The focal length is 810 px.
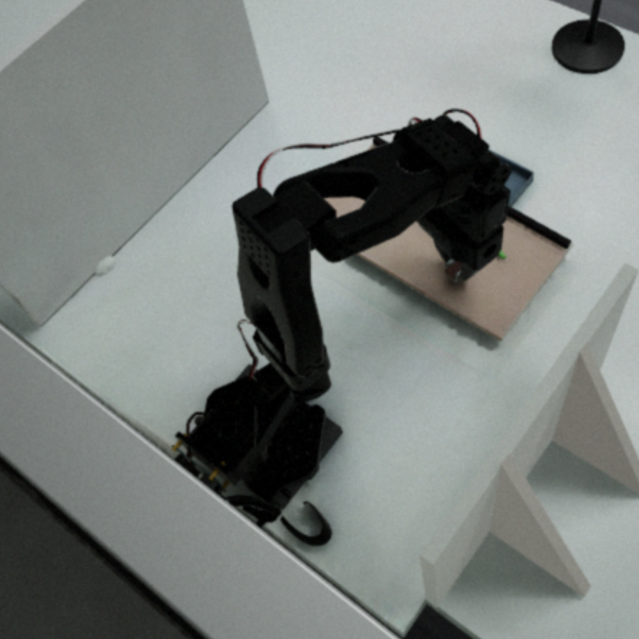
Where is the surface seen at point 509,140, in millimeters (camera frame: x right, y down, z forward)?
(186, -174, 788)

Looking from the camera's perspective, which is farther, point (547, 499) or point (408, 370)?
point (408, 370)

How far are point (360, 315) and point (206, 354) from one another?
14.2 centimetres

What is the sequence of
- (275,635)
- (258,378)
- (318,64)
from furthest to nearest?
1. (318,64)
2. (258,378)
3. (275,635)

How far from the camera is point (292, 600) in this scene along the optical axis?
0.932 ft

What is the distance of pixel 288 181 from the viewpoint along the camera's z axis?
1.606 feet

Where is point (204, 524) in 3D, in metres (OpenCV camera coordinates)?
(-0.043, 0.076, 0.301)

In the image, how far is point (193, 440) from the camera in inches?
23.72

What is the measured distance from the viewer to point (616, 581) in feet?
1.938

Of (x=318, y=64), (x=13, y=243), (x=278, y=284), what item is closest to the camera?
(x=278, y=284)

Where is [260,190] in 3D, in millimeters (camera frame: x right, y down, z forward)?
(-35, -77, 479)

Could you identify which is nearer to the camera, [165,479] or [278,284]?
[165,479]

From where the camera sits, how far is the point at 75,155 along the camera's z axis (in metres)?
0.675

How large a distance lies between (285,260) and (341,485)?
0.254 meters

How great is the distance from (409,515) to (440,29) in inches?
20.69

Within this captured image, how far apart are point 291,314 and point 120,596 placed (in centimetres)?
28.8

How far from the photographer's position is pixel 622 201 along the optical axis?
29.15 inches

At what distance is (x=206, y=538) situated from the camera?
29.8 centimetres

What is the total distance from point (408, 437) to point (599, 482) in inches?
5.93

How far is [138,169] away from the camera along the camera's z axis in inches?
29.34

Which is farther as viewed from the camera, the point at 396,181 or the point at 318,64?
the point at 318,64

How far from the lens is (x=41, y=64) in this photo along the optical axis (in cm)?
59.9
